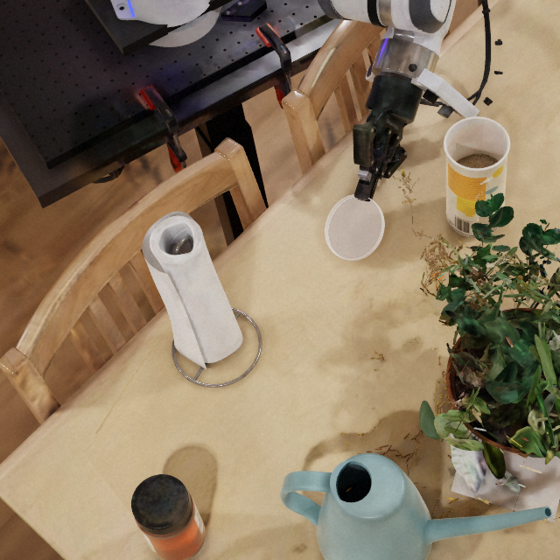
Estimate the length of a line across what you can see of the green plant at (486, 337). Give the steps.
Real size ≈ 34.6 cm
Opposite edges: (486, 200), (486, 471)
Apparent size = 471 − 200 = 271 px
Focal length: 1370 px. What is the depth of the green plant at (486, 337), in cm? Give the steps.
Distance = focal length × real size ÷ apparent size = 1370 × 34.6 ÷ 271 = 174.9 cm
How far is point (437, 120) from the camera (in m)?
2.076
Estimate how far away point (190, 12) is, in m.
2.097
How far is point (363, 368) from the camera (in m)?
1.878
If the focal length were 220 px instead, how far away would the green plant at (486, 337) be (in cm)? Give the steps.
Distance = focal length × real size ÷ apparent size = 220 × 34.6 ÷ 271 = 28.1 cm
